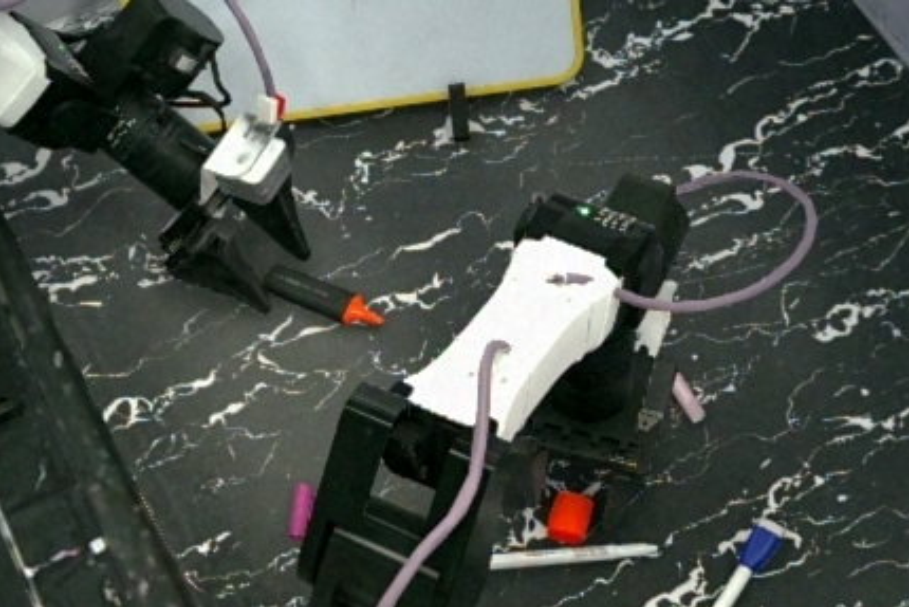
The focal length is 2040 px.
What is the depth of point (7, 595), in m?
1.473
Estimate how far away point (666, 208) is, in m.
1.309
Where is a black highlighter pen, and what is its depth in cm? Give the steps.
Position in the image: (303, 288)
Opposite edges: (265, 275), (382, 322)
Size in pixels = sqrt((382 - 265)**2 + (322 - 275)**2) = 126 px
Physical size ~ 10.1 cm
Distance = focal length * physical size / size in pixels = 2040 * 10.1 / 126 = 163.5 cm
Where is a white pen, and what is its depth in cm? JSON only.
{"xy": [554, 559], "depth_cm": 144.4}
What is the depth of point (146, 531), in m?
1.497
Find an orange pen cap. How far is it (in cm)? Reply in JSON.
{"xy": [573, 512], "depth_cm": 145.2}
